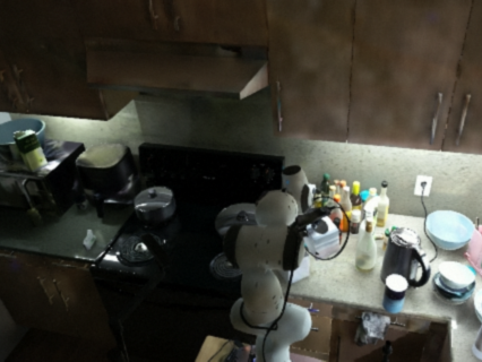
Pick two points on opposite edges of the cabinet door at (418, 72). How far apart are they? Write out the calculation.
Actual span ≈ 35.3 cm
Opposite edges: (352, 69), (455, 75)
Apparent span = sqrt((455 - 352)^2 + (75 - 69)^2) = 103 px
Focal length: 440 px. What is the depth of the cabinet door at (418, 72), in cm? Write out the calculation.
Distance = focal length * actual span / apparent span = 440 * 35.3 / 103 = 150.8 cm
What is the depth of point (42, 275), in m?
2.275
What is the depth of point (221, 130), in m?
2.190
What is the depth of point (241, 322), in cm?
132.2
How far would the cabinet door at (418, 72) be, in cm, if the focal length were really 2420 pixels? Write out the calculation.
Distance = focal length * actual span / apparent span = 2420 * 35.3 / 103 = 829.4 cm
